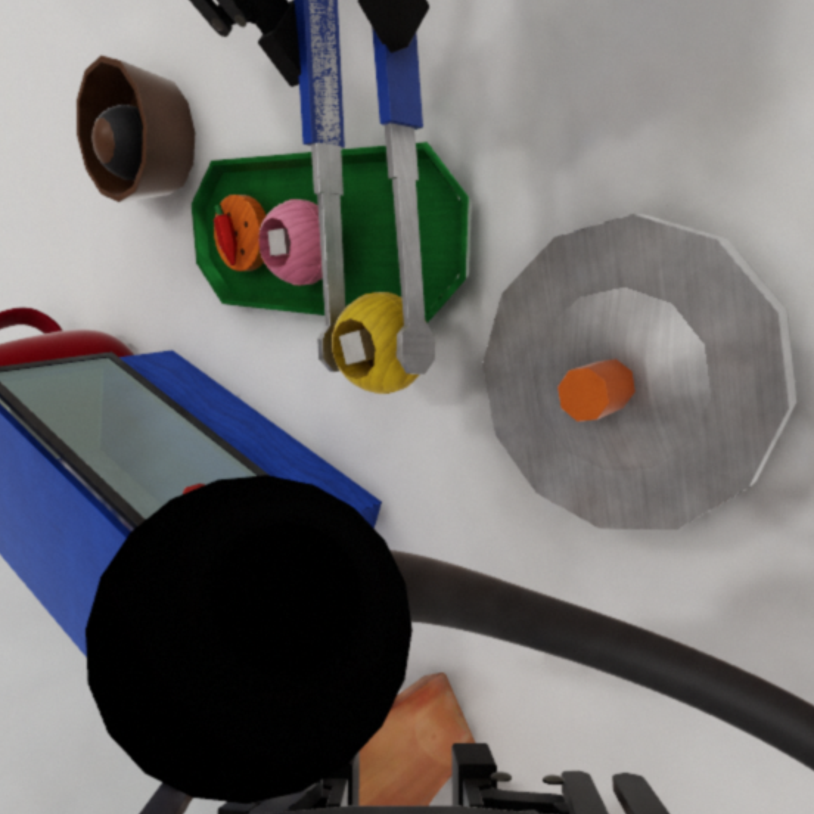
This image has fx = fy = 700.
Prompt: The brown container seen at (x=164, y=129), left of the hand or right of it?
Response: left

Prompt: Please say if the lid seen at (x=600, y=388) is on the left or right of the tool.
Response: right

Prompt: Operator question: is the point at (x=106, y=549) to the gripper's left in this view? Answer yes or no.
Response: yes

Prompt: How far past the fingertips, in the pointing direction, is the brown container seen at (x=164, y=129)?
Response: 15.7 centimeters

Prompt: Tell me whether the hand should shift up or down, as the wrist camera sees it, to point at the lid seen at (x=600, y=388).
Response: up

